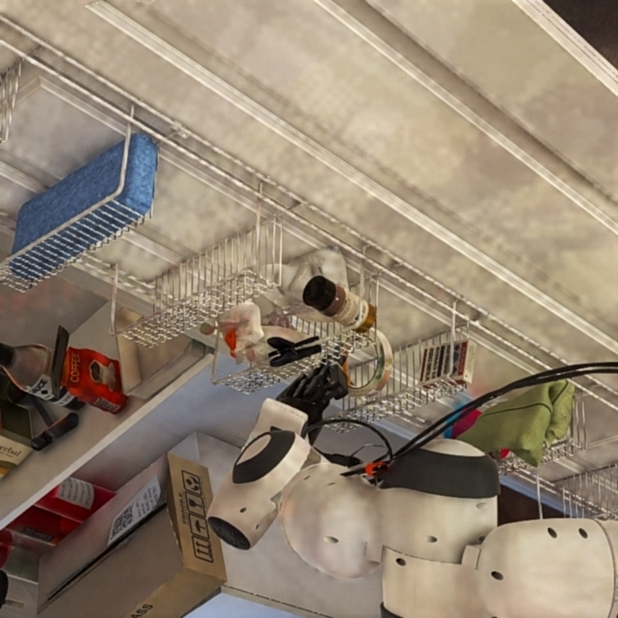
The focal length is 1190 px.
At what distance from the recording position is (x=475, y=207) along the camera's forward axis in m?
1.518

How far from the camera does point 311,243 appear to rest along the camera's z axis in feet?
5.278

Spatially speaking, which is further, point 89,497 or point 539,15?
point 89,497

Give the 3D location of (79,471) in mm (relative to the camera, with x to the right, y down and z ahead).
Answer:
(-519, 366, 2678)

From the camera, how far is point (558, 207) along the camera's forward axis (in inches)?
59.52

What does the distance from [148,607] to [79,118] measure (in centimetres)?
127.8

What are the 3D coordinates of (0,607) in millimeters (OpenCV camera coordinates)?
(-675, 652, 2595)

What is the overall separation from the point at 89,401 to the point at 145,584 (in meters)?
0.499

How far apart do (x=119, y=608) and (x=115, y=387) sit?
0.567m

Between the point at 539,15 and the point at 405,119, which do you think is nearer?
the point at 539,15

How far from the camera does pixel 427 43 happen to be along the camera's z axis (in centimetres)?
124.7

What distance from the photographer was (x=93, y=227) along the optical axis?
138.0cm

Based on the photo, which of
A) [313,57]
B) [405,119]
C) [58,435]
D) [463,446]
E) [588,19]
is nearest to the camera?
[463,446]

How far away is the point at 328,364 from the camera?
1753 mm

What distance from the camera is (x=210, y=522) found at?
5.118 feet

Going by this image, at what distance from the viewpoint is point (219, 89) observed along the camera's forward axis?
132.9cm

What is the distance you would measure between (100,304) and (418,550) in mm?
1252
